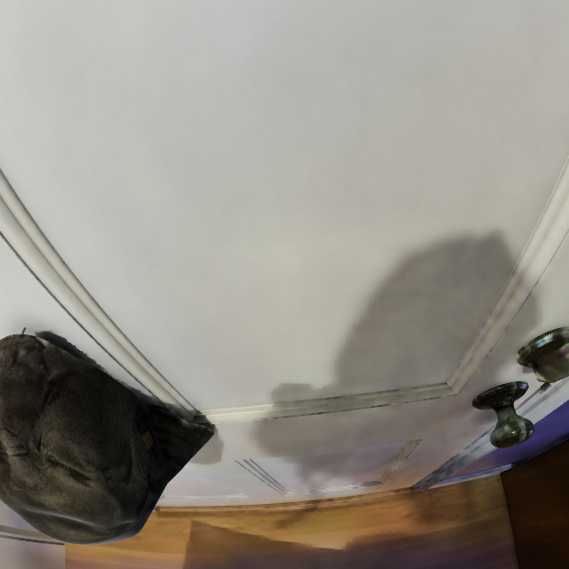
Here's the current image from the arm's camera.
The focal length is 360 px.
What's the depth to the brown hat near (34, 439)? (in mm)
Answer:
161 millimeters or so.
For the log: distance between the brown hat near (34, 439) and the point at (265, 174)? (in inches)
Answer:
I'd say 7.4 inches.
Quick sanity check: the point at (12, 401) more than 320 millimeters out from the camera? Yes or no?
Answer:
No.
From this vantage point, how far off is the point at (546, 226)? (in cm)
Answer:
15.8 centimeters or so.
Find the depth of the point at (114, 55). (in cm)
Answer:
Estimated at 9.8 centimeters.
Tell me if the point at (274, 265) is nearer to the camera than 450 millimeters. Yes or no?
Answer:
Yes.
